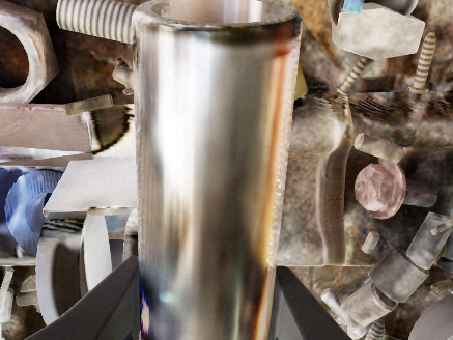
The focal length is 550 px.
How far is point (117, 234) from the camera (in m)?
0.218
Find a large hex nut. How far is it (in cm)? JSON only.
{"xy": [18, 24], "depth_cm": 17.7}
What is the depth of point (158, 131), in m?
0.087
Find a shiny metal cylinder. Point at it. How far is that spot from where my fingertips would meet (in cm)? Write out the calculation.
Where the fingertips would meet: at (207, 283), depth ~ 11.8 cm
Shiny metal cylinder: at (218, 98), depth ~ 8.2 cm
Ahead = object depth - fingertip depth = 8.2 - 11.8 = -3.6 cm
Right of the fingertips ~ 0.2 cm
Down from the fingertips ~ -3.5 cm
Distance = sqrt(ahead**2 + right**2 + down**2) = sqrt((-3.6)**2 + 0.2**2 + (-3.5)**2) = 5.0 cm
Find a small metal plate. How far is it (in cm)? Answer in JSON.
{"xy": [28, 118], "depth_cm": 18.8}
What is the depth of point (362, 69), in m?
0.193
